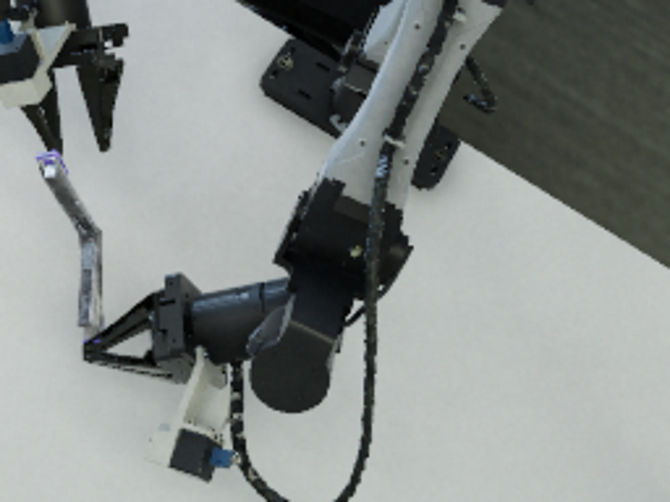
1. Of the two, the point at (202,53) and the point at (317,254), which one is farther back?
point at (202,53)
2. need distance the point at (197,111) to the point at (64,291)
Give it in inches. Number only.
9.0
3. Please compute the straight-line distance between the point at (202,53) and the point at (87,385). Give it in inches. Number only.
14.3
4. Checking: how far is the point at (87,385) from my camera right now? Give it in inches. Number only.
41.7
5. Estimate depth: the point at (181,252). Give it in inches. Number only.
44.8
